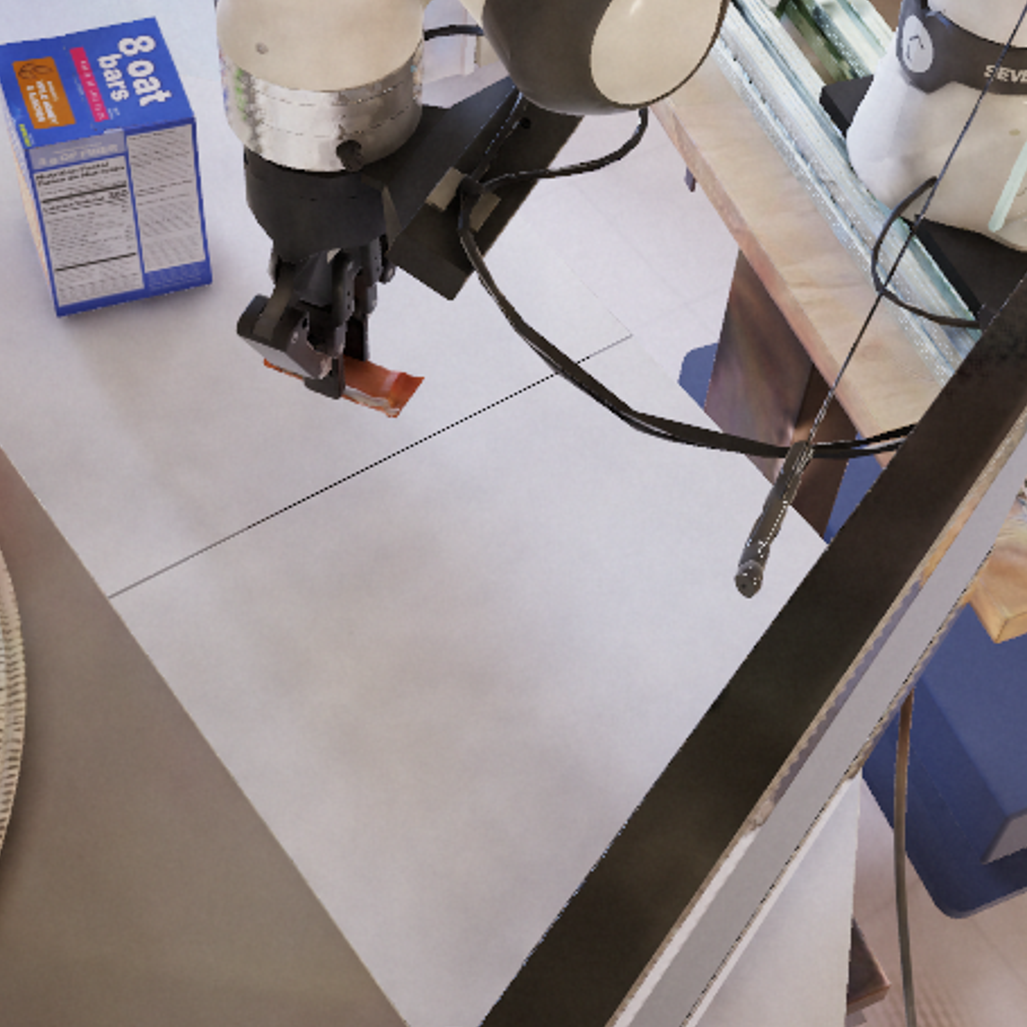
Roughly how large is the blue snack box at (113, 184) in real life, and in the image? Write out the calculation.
True size ≈ 16.0 cm
Edge pixels: (81, 31), (138, 300)
Size in the image = √((138 − 81)² + (300 − 31)²) = 275 px
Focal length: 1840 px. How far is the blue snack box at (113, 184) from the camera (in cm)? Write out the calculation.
Distance from the camera = focal length × true size / size in the image = 1840 × 16.0 / 275 = 107.1 cm
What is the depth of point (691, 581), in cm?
102.5
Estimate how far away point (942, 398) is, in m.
0.74
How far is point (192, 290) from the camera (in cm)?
111.5
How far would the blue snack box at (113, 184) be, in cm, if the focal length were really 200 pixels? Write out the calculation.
Distance from the camera = focal length × true size / size in the image = 200 × 16.0 / 275 = 11.6 cm
